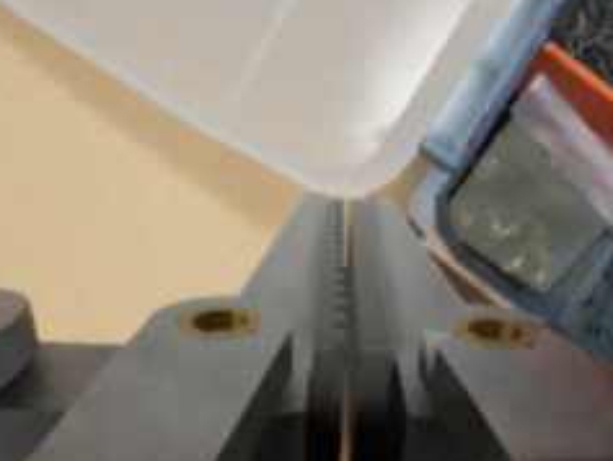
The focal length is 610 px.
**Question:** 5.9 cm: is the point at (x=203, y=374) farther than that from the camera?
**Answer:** no

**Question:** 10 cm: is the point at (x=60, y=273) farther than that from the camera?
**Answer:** yes

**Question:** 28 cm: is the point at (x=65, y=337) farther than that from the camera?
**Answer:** no

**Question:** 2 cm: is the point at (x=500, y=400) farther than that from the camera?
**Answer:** yes

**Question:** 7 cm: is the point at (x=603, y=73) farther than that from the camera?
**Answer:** yes

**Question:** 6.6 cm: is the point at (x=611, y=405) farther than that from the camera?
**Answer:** no

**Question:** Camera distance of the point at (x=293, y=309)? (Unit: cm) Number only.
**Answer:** 5.9

